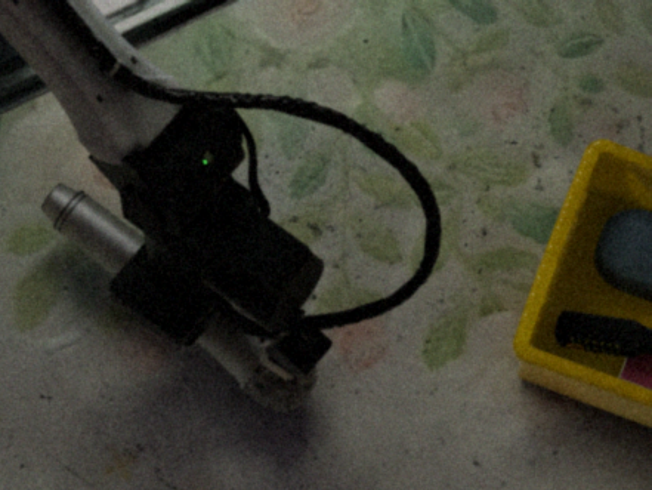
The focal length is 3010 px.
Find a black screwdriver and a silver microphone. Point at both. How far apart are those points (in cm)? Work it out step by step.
Black screwdriver: at (617, 341), depth ≈ 216.4 cm
Silver microphone: at (80, 215), depth ≈ 216.3 cm
Gap across the image ≈ 39.6 cm
Depth gap = 216.4 − 216.3 = 0.1 cm
Distance = √(gap across the image² + depth gap²) = √(39.6² + 0.1²) = 39.6 cm
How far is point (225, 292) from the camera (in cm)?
198.8
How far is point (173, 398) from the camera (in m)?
2.187
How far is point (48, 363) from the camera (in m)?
2.194
